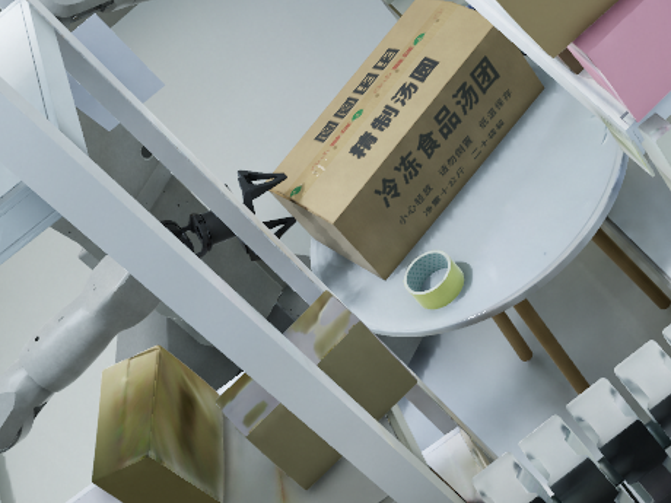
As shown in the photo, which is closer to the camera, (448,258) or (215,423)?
(215,423)

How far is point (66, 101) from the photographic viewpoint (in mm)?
1274

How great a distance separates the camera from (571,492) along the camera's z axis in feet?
4.671

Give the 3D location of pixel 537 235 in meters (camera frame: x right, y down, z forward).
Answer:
(0.322, -0.026, 2.016)

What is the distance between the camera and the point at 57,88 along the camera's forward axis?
1278mm

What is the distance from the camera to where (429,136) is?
2105 millimetres

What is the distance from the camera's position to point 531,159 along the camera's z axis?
2.128 meters

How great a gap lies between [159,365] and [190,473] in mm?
161

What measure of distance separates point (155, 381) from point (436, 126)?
2.233ft

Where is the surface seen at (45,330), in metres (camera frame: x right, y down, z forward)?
(-0.482, 0.131, 2.086)

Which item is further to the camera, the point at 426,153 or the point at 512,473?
the point at 426,153

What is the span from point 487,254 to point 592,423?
657 mm

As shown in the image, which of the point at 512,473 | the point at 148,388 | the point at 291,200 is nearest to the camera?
the point at 512,473

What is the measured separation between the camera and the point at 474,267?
205.2 centimetres

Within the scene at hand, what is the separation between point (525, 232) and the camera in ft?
6.676

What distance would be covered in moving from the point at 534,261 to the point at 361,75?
0.494m

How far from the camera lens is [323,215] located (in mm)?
2069
